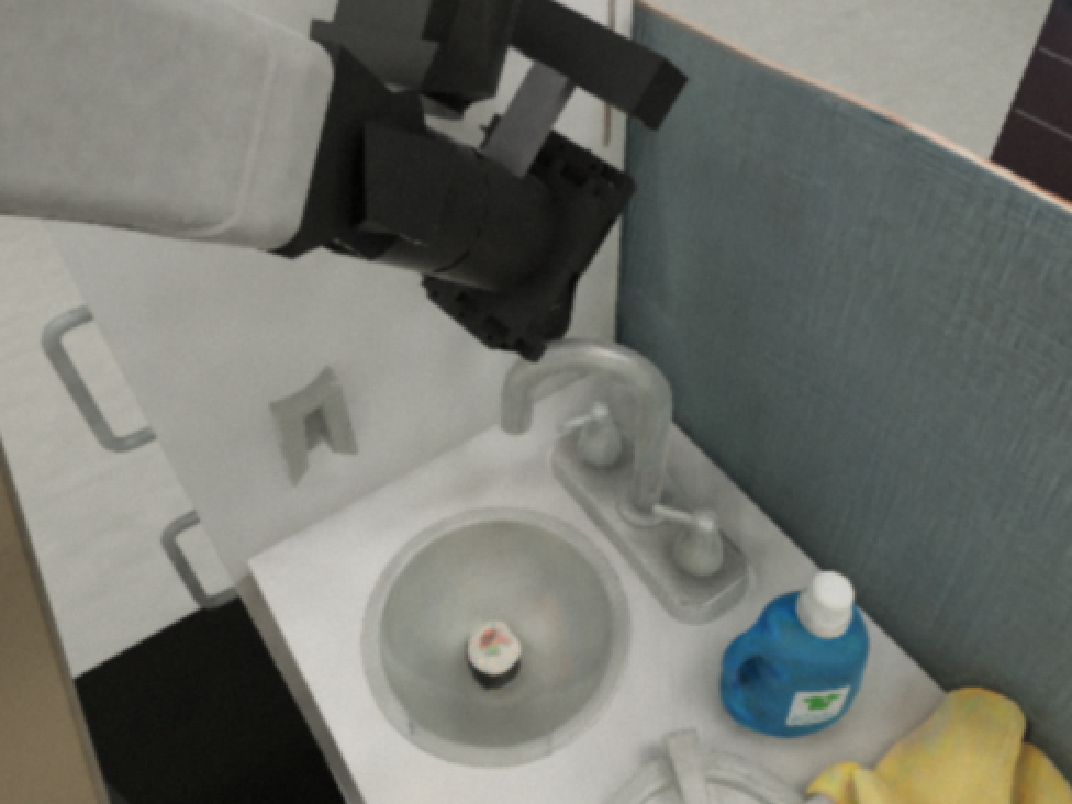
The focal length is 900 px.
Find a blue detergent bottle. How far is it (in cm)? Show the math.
Pixel: (789, 697)
Endpoints: (729, 645), (860, 685)
Apparent size = sqrt((860 - 729)^2 + (685 - 645)^2) = 137 px
True size: about 6.7 cm
Distance = focal length * true size / apparent size = 900 * 6.7 / 137 = 44.0 cm
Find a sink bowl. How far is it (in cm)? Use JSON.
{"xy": [548, 583], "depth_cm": 59.3}
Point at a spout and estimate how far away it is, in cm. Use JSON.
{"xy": [653, 398], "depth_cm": 48.8}
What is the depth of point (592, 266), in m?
0.601
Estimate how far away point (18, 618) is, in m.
0.444
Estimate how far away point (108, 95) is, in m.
0.176
